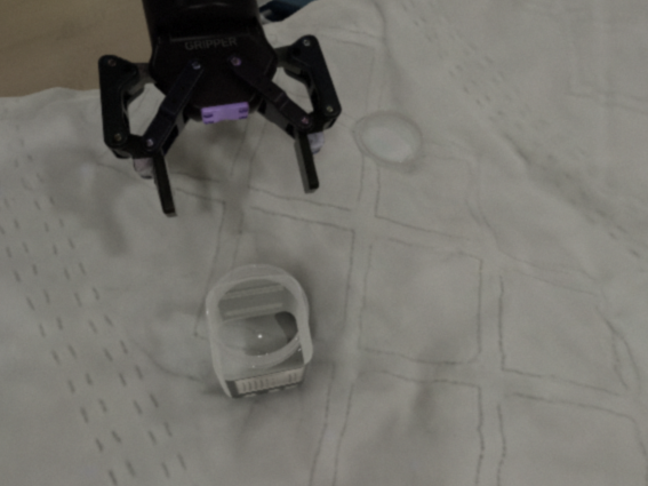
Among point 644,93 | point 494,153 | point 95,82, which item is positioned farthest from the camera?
point 95,82

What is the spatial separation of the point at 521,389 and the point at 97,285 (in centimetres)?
33.5

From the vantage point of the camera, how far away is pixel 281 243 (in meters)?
0.42

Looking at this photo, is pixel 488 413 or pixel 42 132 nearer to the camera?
pixel 488 413

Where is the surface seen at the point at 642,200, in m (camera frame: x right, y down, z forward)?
(0.323, -0.043, 0.489)

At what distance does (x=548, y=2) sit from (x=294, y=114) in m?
0.46

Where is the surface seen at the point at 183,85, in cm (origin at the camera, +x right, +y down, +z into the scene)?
(-8.8, -9.8, 30.9)

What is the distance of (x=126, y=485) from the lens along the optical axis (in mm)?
324

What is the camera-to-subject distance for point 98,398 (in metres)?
0.35

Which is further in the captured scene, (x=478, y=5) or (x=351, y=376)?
(x=478, y=5)

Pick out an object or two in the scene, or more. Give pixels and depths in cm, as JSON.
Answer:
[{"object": "jar", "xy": [260, 296], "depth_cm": 37.3}]

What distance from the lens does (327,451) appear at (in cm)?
35.7

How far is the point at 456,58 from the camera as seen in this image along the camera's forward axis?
558 mm

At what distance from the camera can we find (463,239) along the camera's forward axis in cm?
44.0

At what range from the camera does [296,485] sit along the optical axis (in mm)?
347

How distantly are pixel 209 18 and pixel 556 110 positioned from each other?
395mm

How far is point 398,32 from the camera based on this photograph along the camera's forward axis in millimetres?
555

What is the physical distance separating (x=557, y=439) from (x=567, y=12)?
20.24 inches
